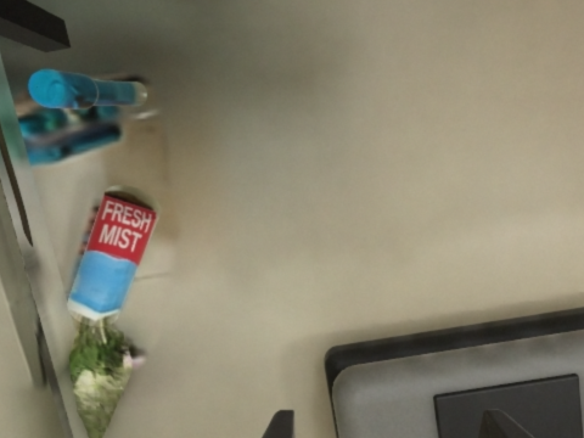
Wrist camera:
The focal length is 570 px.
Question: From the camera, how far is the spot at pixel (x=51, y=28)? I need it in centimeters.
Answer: 85.2 cm

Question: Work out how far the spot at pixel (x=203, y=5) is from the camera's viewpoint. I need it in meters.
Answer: 0.898 m

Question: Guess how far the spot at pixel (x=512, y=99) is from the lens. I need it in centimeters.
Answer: 90.0 cm

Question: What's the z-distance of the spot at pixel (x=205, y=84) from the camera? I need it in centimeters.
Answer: 91.1 cm

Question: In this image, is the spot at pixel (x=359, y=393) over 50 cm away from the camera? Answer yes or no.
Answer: yes

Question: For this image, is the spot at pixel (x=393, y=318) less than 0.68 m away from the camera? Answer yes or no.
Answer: no

